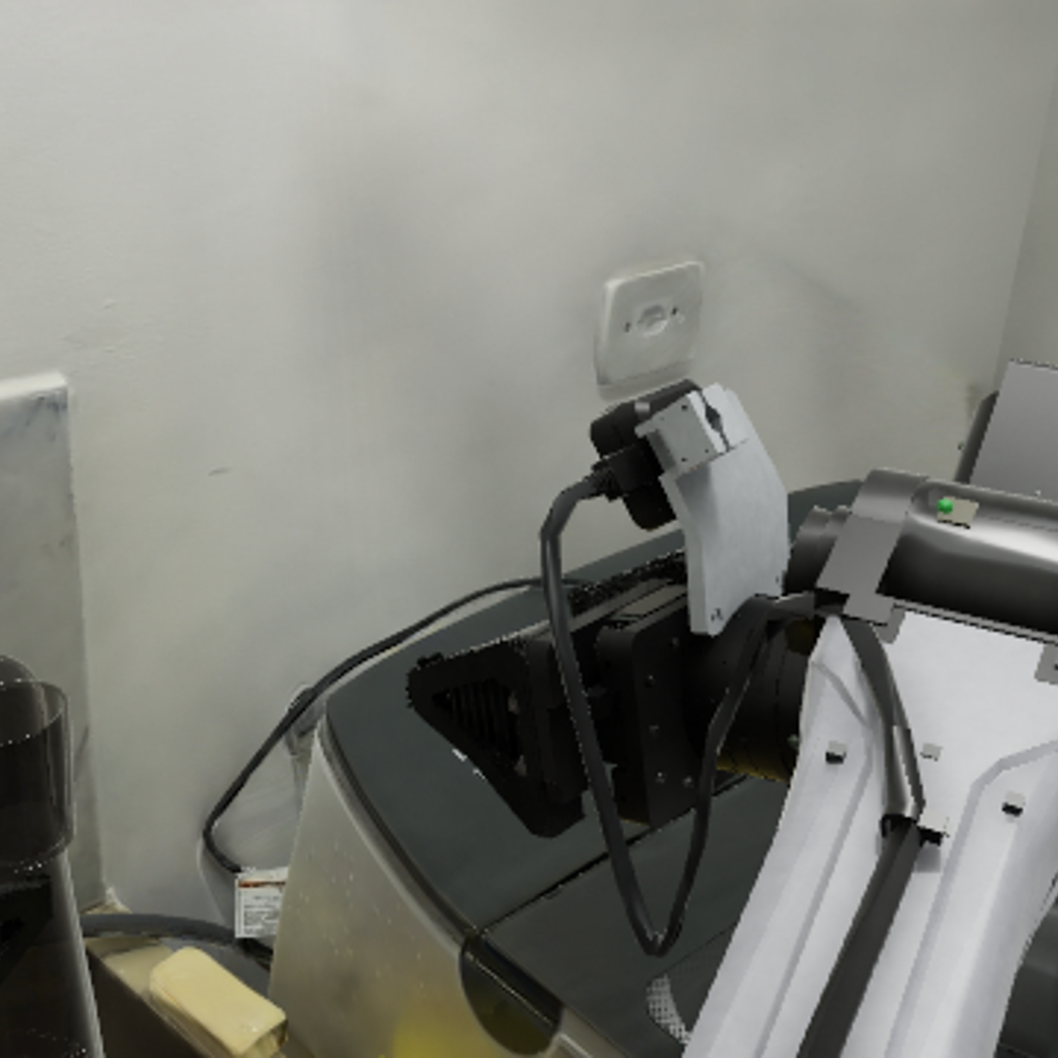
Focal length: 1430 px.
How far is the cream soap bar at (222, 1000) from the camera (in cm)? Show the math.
Physical span ≈ 4.3 cm
Edges: (194, 1039), (239, 979)
Span in the image = √((239 − 194)² + (1039 − 979)²) = 75 px
Distance = focal length × physical span / span in the image = 1430 × 4.3 / 75 = 82.0 cm
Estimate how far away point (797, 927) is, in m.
0.264
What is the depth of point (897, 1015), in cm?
24.6
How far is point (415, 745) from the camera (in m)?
0.819
